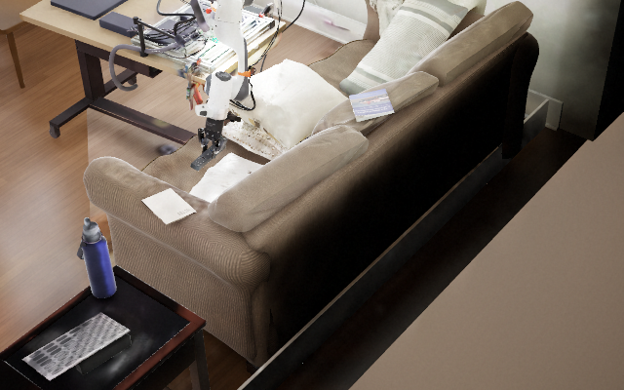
- Which one is farther, camera-wise: point column 357, row 230 or the grey patterned panel at column 82, row 345?
- point column 357, row 230
- Tell me which of the blue bottle at column 95, row 241 and the dark grey remote control at column 197, row 163 is more distant from the lens.
- My answer is the dark grey remote control.
- Depth to the brown sofa cushion at column 490, row 33, please. In metres, please.
- About 4.34 meters.
- Could you work out the distance between the white notepad at column 173, row 213 and the brown sofa cushion at column 490, row 33 in metres?
- ~1.68 meters
- Tell me how far into the scene the white notepad at column 173, row 213 sits, measured from the camera. In metres, please.
- 3.63 meters, roughly.
- In this image, is point column 249, row 18 over 12 meters away from the camera?
- No.
- Depth reading at point column 439, row 51 in metres?
- Looks like 4.25 meters.
